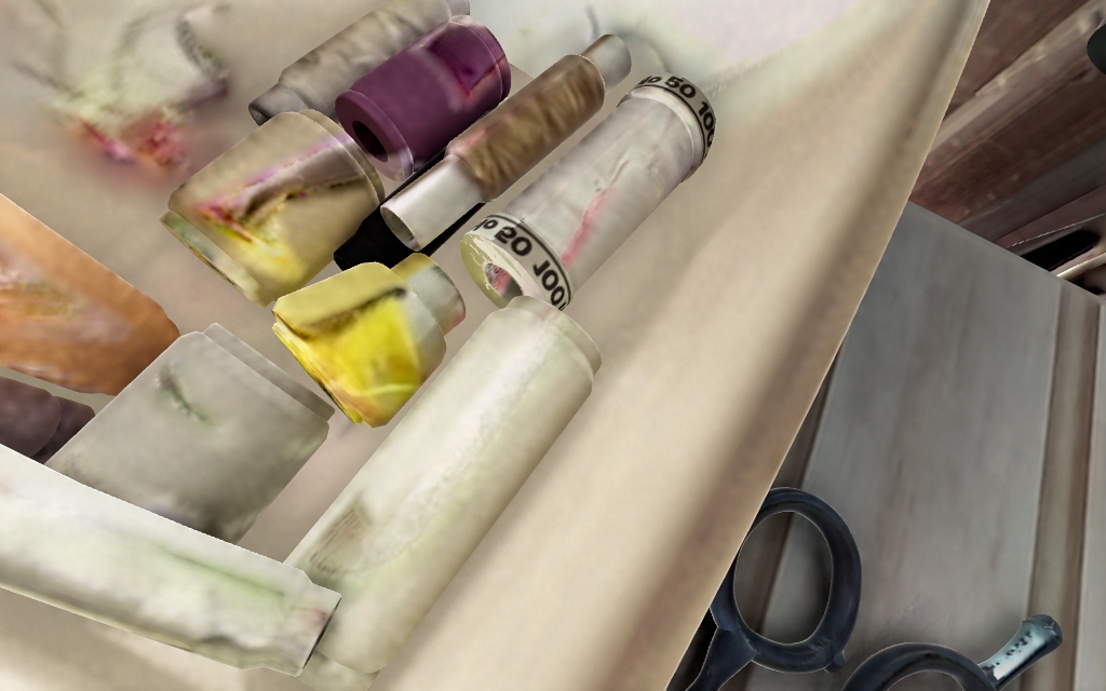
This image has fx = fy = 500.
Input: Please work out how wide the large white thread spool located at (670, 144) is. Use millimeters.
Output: 17
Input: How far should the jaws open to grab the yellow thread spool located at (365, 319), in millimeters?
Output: 24
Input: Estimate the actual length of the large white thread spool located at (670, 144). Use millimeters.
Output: 52
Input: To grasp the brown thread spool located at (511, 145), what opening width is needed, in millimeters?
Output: 11
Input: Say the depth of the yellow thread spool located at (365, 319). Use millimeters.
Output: 66
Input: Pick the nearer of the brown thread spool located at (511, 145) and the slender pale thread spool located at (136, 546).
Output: slender pale thread spool
